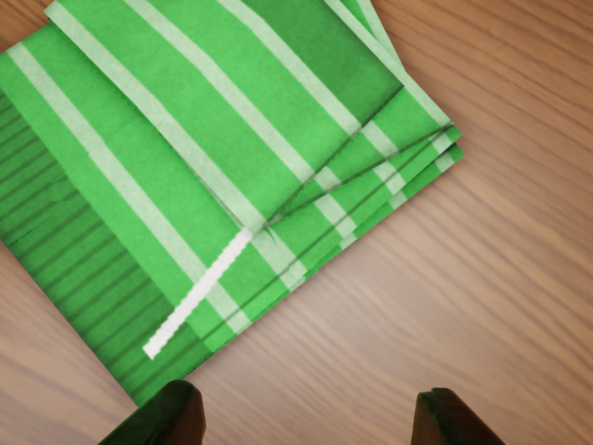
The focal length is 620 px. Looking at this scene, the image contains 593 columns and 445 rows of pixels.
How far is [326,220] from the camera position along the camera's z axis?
234mm

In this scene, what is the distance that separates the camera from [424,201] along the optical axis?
0.861 ft

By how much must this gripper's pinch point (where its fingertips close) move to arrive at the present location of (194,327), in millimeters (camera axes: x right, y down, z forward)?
(-39, 8, 127)

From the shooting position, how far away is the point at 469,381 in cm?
24.9

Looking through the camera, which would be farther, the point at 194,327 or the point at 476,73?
the point at 476,73

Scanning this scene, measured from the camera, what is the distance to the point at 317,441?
0.788 ft

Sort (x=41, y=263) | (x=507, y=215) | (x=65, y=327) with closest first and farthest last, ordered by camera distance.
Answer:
(x=41, y=263) < (x=65, y=327) < (x=507, y=215)

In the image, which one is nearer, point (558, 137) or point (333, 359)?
point (333, 359)

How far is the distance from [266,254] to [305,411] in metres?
0.07

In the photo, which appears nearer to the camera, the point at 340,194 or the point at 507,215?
the point at 340,194

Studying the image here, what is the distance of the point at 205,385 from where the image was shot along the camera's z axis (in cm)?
24.1

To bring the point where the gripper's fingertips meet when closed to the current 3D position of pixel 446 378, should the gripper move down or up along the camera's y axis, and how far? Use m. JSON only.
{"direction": "down", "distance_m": 0.032}

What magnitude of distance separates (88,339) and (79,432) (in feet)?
0.14

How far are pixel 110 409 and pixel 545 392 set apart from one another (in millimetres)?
173

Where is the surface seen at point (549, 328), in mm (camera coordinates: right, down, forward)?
(105, 44, 256)

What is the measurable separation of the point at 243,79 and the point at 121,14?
0.06 m

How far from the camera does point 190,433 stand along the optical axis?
8.7 centimetres

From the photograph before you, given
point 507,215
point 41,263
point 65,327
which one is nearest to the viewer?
point 41,263

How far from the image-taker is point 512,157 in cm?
26.9

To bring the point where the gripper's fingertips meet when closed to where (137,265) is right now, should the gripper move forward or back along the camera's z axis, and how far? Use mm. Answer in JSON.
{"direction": "forward", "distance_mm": 127}

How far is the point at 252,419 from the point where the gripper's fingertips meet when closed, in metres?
0.15

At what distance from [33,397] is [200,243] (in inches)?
3.46

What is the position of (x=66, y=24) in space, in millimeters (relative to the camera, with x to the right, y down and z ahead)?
(-93, -80, 249)

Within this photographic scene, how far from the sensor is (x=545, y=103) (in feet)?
0.90

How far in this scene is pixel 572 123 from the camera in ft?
0.90

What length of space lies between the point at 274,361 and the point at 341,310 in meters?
0.03

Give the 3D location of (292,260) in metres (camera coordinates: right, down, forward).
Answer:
(-0.002, 0.014, 0.231)
